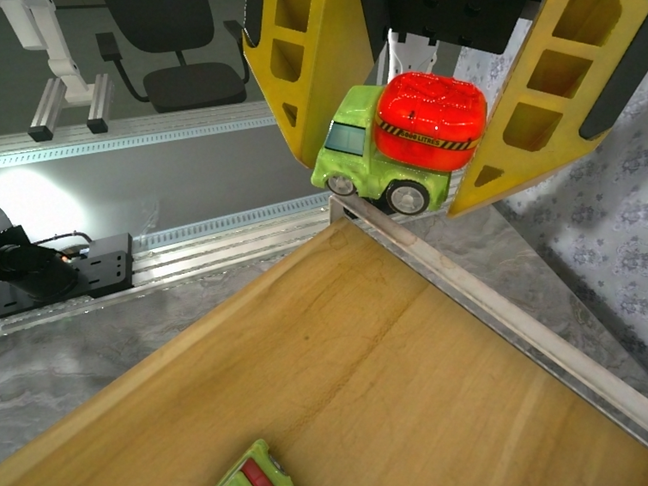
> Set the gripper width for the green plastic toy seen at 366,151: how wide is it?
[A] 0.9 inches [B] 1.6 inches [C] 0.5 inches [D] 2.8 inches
B
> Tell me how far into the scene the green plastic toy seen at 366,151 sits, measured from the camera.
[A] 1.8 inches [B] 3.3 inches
B
